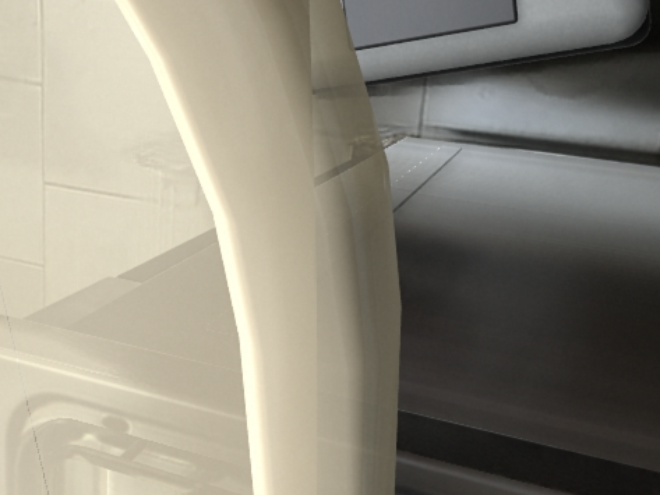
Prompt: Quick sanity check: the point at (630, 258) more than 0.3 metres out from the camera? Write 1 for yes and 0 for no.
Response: 1

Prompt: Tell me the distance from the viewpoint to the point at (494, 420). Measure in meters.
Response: approximately 0.286 metres

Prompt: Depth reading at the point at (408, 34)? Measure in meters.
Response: approximately 0.893 metres

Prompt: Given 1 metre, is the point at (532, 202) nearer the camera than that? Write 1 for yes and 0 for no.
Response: 1

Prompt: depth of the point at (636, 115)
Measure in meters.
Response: approximately 1.027 metres

